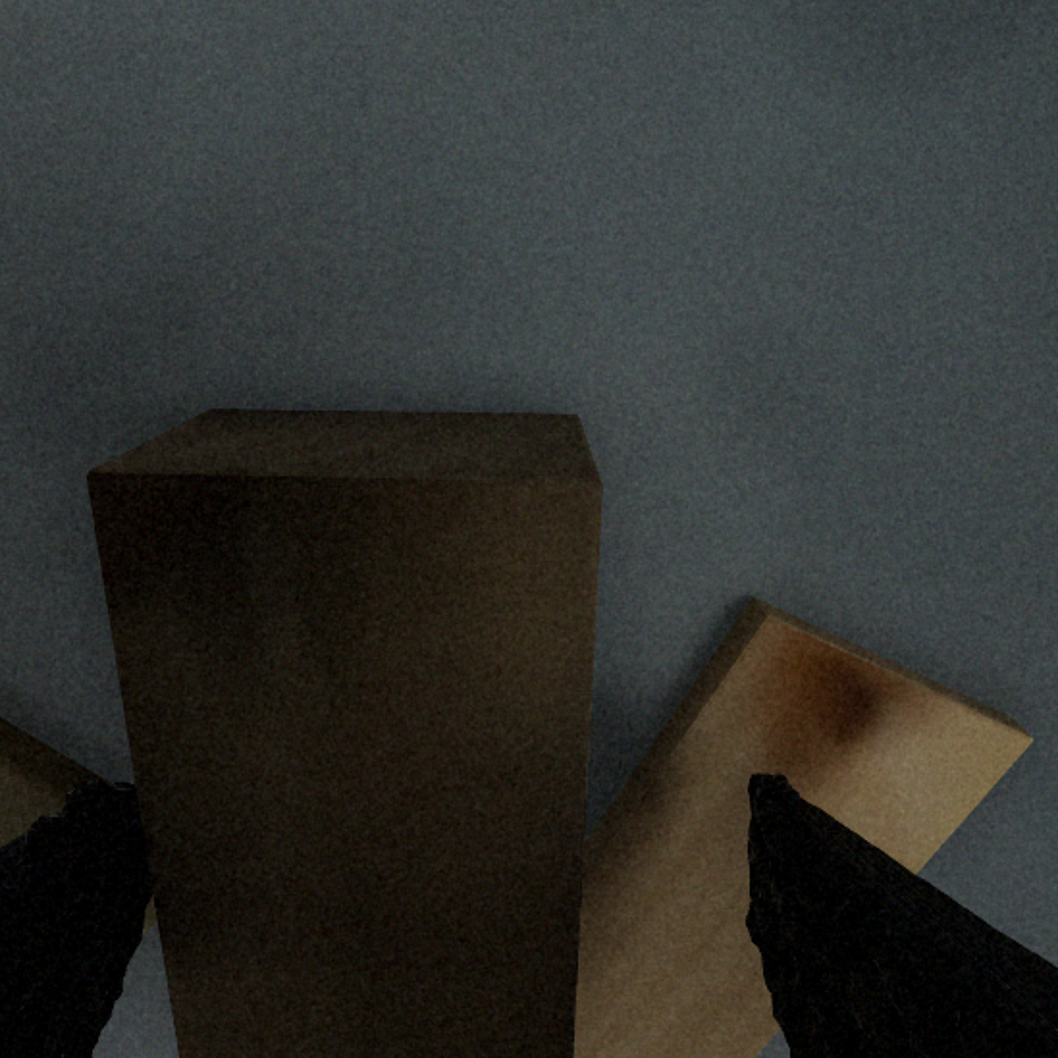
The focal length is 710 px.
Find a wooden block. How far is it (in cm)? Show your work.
Position in the image: (307, 654)
Opposite edges: (139, 802), (585, 802)
Size in the image = 585 - 139 = 446 px
Actual size ≈ 4.8 cm
Depth = focal length · actual size / size in the image = 710 · 4.8 / 446 = 7.6 cm
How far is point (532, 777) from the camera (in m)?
0.073
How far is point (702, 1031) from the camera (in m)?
0.122
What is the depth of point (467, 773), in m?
0.073
